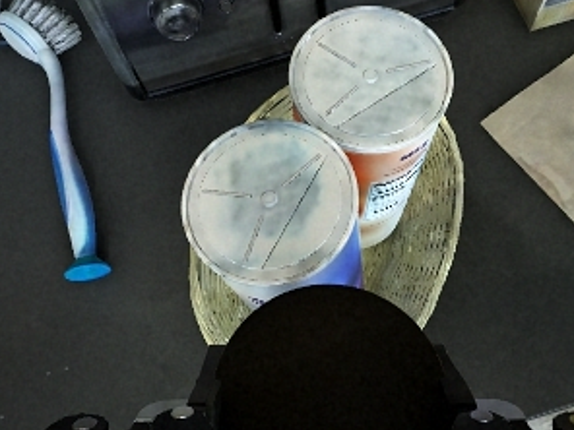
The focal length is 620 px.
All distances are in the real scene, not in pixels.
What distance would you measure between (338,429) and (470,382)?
0.294 m

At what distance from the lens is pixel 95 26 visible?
418 millimetres

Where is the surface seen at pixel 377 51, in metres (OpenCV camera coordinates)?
(0.043, -0.078, 0.292)

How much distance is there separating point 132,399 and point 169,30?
0.252 meters

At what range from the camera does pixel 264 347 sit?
0.161 meters

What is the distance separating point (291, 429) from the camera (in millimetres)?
151

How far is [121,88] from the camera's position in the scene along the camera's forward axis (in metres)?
0.524

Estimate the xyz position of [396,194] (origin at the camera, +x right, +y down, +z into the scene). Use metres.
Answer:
(0.062, -0.012, 0.351)

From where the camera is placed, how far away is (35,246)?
0.480 m

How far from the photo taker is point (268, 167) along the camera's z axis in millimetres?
275

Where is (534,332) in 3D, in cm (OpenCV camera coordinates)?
(16.9, 8.0, 42.4)

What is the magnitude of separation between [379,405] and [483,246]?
1.049ft

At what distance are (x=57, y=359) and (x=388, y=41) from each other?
0.319 meters

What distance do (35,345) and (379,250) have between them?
9.96 inches

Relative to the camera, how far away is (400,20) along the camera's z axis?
0.298 meters

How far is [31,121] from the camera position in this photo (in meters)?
0.520

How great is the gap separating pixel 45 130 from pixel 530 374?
413 millimetres

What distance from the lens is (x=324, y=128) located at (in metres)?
0.282
